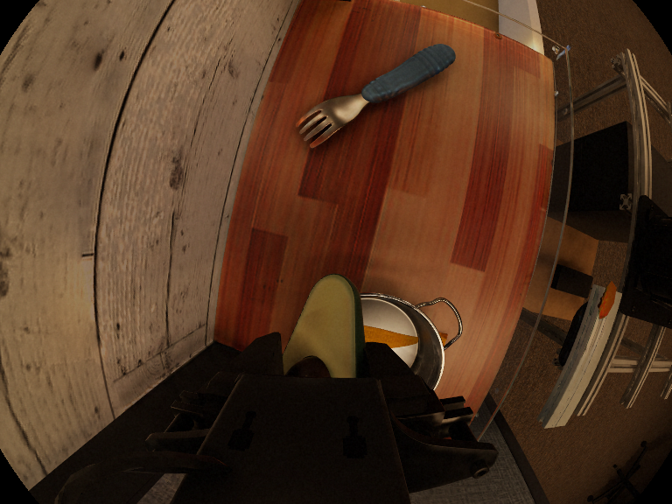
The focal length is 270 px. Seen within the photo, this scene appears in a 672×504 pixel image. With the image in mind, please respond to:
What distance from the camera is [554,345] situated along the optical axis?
67.8cm

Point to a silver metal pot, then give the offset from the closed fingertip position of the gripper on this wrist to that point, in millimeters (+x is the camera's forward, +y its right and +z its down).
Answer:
(382, 311), offset (67, 39, -10)

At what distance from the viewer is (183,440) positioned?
4.9 cm

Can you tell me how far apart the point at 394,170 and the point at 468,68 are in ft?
0.372

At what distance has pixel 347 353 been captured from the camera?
102 mm

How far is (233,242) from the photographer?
0.194 meters

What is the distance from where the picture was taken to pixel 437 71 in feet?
0.505

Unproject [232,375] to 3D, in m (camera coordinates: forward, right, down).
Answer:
(0.077, -0.034, 0.041)

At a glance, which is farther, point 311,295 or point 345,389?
point 311,295

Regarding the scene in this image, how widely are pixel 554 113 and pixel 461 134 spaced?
0.105 m

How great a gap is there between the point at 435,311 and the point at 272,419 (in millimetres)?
172

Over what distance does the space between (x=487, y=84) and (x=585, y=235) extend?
0.619 m

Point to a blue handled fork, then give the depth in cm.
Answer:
(440,57), 14.8 cm

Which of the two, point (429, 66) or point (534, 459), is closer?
point (429, 66)

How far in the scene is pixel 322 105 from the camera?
166 mm

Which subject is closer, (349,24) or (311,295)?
(311,295)

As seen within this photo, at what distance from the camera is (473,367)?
0.186 m

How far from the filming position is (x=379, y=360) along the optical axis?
94mm

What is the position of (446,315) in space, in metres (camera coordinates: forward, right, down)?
(0.184, 0.082, 0.047)
